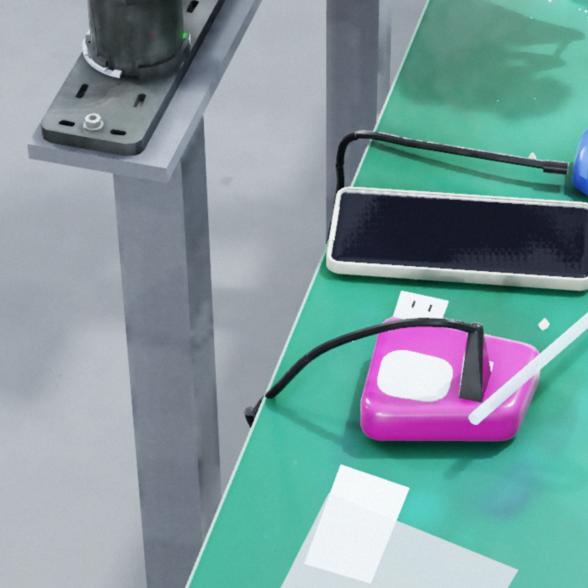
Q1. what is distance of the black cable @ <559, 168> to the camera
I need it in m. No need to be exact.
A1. 1.5 m

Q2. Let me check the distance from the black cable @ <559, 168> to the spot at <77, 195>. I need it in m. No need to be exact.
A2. 1.2 m

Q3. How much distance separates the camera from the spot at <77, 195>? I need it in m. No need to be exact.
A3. 2.6 m

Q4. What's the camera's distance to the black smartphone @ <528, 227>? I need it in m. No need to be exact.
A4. 1.4 m

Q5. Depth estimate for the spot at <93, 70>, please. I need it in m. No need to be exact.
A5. 1.5 m

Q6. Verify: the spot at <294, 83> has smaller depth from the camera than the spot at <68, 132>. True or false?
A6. False

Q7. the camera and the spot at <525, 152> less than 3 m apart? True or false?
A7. True

